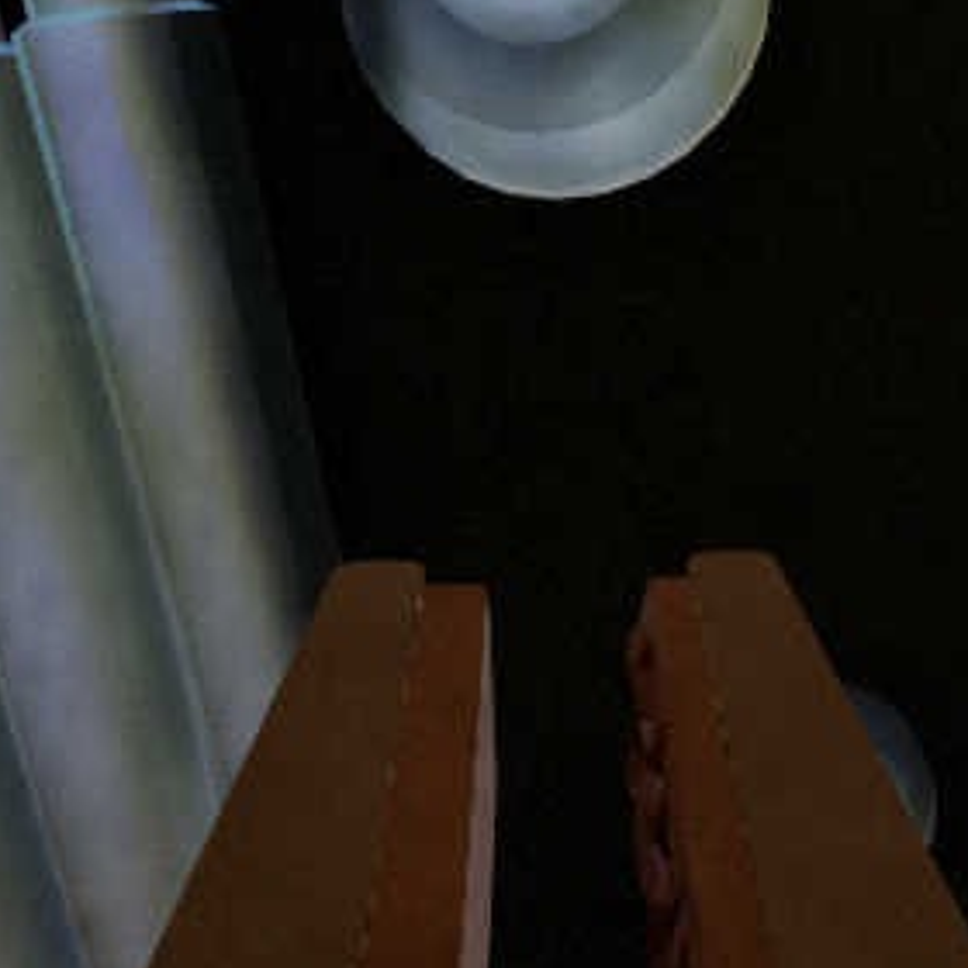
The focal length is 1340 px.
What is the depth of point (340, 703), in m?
0.054
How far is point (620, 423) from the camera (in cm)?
14.3
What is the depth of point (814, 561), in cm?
15.0
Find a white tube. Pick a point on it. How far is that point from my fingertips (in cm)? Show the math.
Where the fingertips would meet: at (559, 681), depth: about 6.8 cm
White tube: at (174, 150), depth: about 11.5 cm
Forward = object depth - fingertip depth = 11.5 - 6.8 = 4.7 cm
Right of the fingertips: about -3.6 cm
Down from the fingertips: about -3.9 cm
Straight-line distance = sqrt(forward^2 + right^2 + down^2) = sqrt(4.7^2 + (-3.6)^2 + (-3.9)^2) = 7.1 cm
